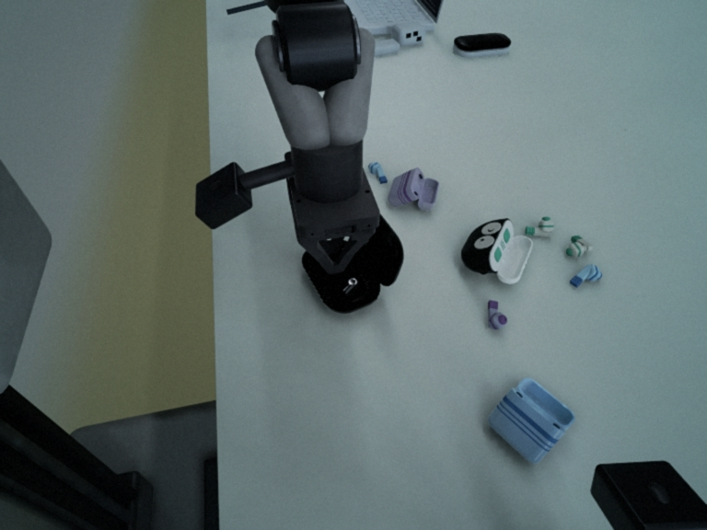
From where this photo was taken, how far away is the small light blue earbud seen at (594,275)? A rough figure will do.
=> About 46 cm
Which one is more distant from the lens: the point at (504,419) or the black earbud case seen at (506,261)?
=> The black earbud case seen at (506,261)
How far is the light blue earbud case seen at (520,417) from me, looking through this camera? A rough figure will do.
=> About 35 cm
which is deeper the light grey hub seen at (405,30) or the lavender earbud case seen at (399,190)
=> The light grey hub
